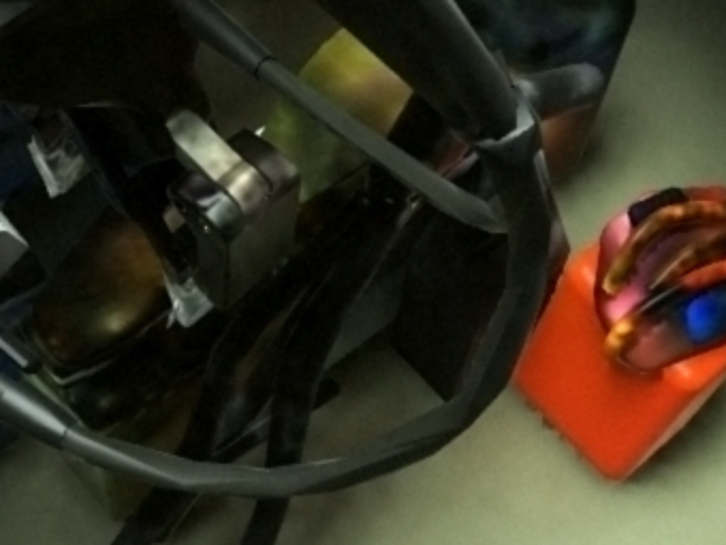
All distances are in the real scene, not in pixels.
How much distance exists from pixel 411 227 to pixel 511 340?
0.354 meters

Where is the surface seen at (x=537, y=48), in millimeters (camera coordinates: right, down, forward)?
(73, -94, 492)

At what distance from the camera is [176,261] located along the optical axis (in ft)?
1.127

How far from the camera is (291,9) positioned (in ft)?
1.812

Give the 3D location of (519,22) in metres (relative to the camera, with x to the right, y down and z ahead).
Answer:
(0.066, -0.105, 0.494)

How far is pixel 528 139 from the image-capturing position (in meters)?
0.107

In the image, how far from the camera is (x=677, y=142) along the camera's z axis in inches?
25.60

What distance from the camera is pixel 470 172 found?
1.545ft

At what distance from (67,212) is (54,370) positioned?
100mm

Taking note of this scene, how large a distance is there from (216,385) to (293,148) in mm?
117

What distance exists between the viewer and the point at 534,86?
1.314ft

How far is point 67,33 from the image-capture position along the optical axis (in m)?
0.253

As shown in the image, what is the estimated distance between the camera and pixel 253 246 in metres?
0.308

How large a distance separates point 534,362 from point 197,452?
0.626 feet
